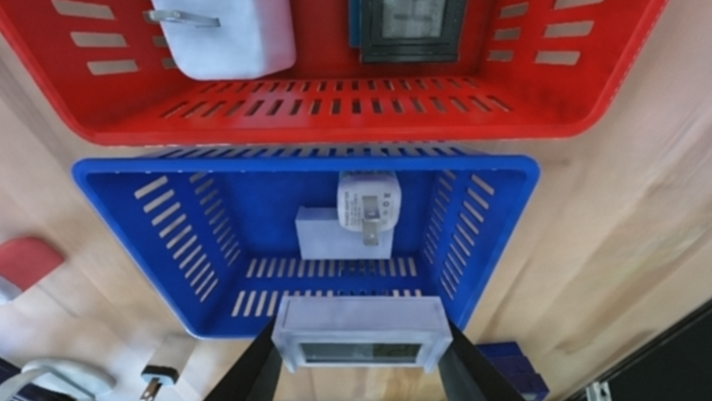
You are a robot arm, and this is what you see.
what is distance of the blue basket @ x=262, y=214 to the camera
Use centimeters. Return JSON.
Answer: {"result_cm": 15.0}
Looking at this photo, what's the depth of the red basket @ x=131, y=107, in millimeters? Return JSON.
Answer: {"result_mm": 76}
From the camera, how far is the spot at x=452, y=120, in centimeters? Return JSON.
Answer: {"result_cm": 6.9}
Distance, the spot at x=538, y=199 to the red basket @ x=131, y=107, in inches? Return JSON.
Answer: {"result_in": 8.2}
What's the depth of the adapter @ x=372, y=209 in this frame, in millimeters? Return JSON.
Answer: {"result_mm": 94}
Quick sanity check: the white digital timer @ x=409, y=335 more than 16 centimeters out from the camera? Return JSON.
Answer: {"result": false}
